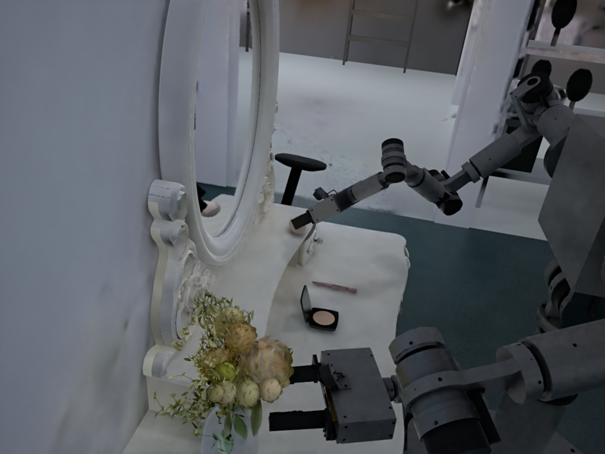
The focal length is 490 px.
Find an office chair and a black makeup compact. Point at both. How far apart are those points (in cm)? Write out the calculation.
Office chair: pixel (305, 163), depth ≈ 216.3 cm
Black makeup compact: pixel (320, 317), depth ≈ 115.4 cm
Gap in the image plane ≈ 49.3 cm
Depth gap = 216.3 - 115.4 = 100.9 cm
Distance = √(gap in the image plane² + depth gap²) = √(49.3² + 100.9²) = 112.3 cm
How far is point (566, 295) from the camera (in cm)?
99.7
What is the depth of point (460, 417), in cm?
46.5
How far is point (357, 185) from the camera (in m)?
1.159
